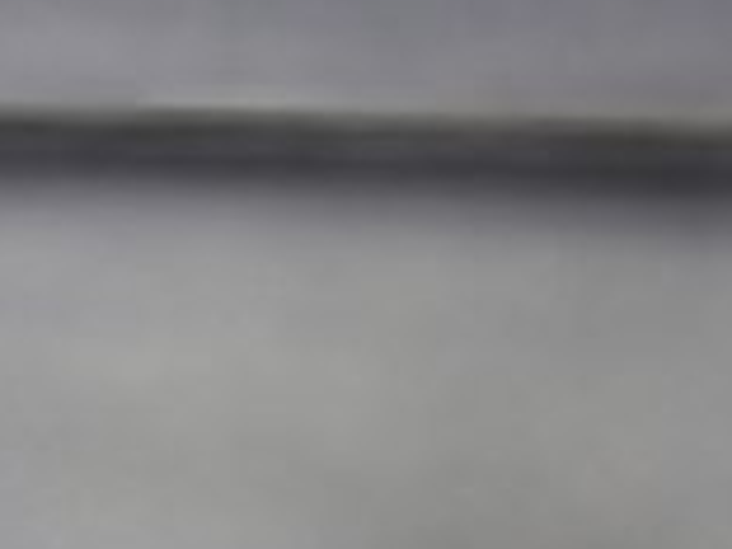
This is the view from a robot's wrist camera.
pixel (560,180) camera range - 15 cm
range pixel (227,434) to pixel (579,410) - 2 cm
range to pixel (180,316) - 15 cm
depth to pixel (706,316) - 15 cm
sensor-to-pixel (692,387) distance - 15 cm
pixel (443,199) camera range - 15 cm
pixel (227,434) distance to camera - 15 cm
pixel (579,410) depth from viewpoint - 15 cm
